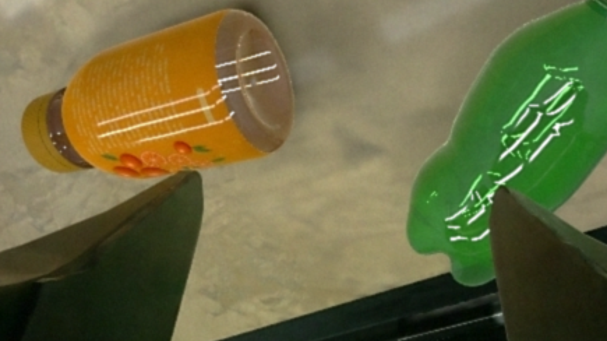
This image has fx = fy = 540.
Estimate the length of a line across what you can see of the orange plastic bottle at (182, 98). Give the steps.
Real span ~ 11.4 cm
Edge pixels: (40, 134), (288, 72)
Span in the image = sqrt((288 - 40)**2 + (134 - 72)**2) = 256 px
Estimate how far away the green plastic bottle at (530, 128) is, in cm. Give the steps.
Real span ~ 5.7 cm
Edge pixels: (470, 88), (593, 170)
Span in the image = sqrt((593 - 470)**2 + (170 - 88)**2) = 148 px
Depth = focal length * real span / span in the image = 540 * 5.7 / 148 = 20.8 cm
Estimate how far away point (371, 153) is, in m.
0.286
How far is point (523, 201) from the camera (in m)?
0.135
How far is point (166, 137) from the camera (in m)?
0.218
